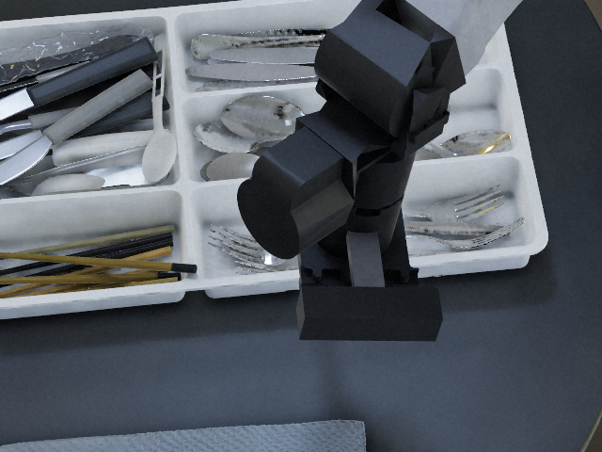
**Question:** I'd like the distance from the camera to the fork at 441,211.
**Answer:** 1.66 metres

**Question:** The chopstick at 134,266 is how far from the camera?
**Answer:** 1.60 metres

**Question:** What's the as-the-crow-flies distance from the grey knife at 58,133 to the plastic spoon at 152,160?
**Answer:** 0.08 metres

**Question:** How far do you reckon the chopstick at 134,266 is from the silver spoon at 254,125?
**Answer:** 0.17 metres

